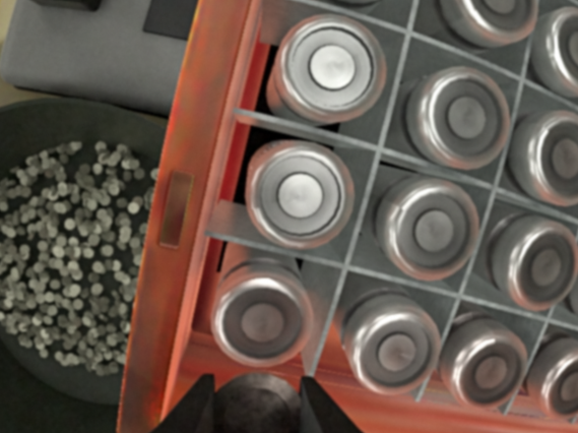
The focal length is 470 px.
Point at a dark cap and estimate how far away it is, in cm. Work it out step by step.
Location: (245, 408)
Endpoints: (213, 416), (300, 416)
Apparent size = 300 - 213 = 87 px
Real size: about 2.1 cm
Depth = focal length * real size / apparent size = 470 * 2.1 / 87 = 11.3 cm
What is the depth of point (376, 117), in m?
0.15
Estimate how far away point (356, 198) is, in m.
0.15
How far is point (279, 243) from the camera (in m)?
0.14
